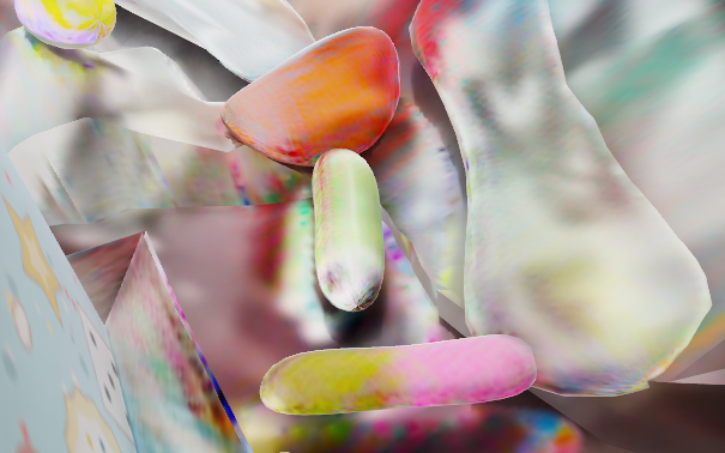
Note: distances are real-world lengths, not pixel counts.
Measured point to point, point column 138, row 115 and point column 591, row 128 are three inches apart.
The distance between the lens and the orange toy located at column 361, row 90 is five inches.
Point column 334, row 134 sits five inches from the camera.
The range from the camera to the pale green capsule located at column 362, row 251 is five inches.
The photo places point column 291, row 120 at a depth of five inches.
